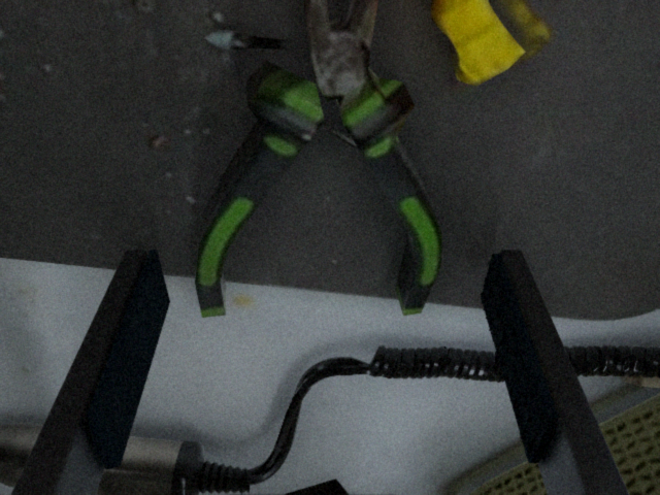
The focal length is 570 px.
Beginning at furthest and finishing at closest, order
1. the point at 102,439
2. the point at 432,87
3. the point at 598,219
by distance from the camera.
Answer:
the point at 598,219 > the point at 432,87 > the point at 102,439

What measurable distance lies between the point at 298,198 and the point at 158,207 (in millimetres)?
41

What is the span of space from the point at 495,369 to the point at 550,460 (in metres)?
0.074

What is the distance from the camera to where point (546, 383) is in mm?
122

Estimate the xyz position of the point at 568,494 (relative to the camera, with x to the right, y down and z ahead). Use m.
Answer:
(0.047, 0.048, 0.111)

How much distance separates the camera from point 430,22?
0.430 ft

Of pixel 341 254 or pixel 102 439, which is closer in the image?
pixel 102 439

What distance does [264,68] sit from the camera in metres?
0.129

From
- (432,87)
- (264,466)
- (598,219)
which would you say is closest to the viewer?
(432,87)

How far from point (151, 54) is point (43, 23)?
25mm

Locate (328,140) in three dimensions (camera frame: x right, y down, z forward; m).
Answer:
(0.000, -0.028, 0.150)

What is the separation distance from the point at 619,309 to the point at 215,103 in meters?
0.145

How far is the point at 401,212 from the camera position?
0.147 meters

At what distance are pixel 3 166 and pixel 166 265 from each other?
5.2 centimetres

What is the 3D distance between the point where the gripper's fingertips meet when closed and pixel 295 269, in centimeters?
1.9

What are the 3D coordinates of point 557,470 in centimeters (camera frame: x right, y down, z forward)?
(4.7, 4.6, 11.7)

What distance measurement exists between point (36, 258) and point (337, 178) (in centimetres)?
9.8

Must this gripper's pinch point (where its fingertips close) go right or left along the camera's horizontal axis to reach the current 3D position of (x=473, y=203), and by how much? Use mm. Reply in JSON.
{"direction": "right", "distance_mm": 43}

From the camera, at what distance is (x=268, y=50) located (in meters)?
0.135

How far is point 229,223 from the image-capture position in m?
0.149

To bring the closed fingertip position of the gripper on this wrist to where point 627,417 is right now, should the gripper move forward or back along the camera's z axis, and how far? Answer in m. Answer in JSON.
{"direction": "forward", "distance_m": 0.054}

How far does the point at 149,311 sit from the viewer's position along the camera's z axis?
149 mm

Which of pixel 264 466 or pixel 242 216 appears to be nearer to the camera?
pixel 242 216

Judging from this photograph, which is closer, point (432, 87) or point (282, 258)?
point (432, 87)

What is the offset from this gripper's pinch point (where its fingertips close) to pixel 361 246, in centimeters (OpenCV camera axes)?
(1.1, -0.8, 1.1)

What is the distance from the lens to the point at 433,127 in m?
0.148

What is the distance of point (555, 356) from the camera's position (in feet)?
0.418
